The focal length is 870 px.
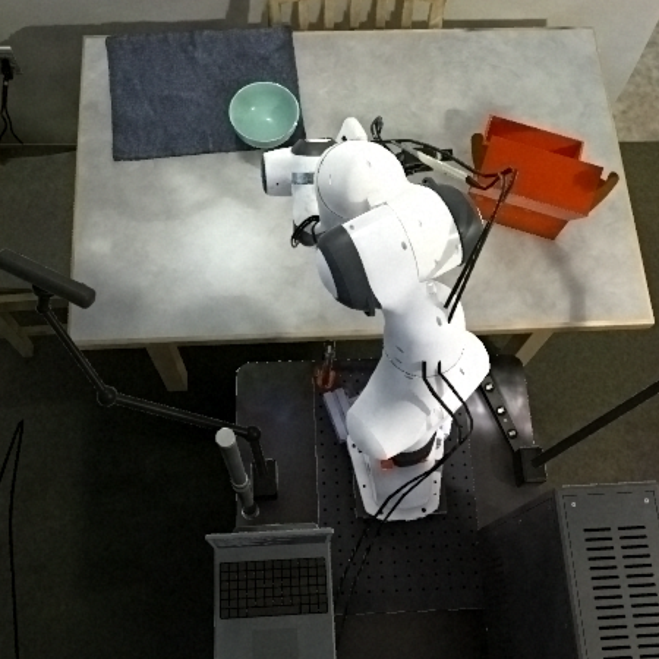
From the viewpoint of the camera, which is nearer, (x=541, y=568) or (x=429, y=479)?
(x=541, y=568)

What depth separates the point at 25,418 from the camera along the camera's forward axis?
8.055 feet

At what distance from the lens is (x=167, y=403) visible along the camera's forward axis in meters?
2.485

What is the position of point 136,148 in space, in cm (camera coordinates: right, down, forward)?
(-42.2, -39.7, 189.4)

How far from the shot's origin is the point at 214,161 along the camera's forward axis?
6.213 ft

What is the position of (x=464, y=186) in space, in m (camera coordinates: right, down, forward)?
(0.297, -0.314, 1.898)

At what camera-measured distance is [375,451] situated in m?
1.303

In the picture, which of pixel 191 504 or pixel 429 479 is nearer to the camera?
pixel 429 479

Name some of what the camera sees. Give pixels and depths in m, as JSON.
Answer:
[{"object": "orange cardboard box", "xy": [558, 189], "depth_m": 1.572}, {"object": "mint green bowl", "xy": [264, 113], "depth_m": 1.926}]

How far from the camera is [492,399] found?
5.740 ft

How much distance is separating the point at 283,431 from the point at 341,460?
0.133 meters

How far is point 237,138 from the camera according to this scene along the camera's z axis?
6.276 ft

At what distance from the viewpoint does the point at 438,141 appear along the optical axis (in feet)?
6.342

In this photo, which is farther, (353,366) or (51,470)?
(51,470)

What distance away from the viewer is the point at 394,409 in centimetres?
125.9

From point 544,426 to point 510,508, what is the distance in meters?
0.854

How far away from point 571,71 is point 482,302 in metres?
0.632

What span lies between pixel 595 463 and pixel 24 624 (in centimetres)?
160.3
